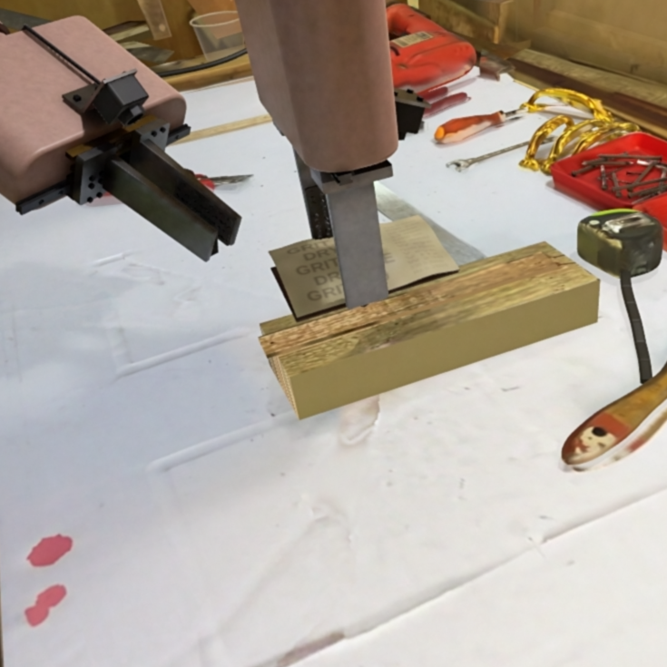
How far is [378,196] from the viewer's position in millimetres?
741

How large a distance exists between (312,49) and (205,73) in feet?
2.641

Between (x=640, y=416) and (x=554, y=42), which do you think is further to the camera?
(x=554, y=42)

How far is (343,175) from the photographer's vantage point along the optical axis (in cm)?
37.5

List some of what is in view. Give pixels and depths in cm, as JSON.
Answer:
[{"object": "thin tan wooden strip", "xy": [438, 291], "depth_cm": 52.1}]

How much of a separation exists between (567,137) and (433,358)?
1.144 ft

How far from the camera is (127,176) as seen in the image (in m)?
0.508

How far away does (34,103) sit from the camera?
502 millimetres

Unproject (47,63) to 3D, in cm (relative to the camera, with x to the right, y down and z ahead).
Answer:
(-18.5, -17.6, 52.9)

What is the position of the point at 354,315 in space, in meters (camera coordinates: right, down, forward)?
(0.014, -0.012, 0.512)

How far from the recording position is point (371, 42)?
34.7cm

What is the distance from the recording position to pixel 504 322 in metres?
0.503

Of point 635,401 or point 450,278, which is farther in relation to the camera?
point 450,278

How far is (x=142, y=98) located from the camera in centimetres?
49.7

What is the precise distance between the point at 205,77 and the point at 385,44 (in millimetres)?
797

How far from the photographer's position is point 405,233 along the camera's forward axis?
0.503 metres

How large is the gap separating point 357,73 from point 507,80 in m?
0.669

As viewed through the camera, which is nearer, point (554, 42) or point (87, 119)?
point (87, 119)
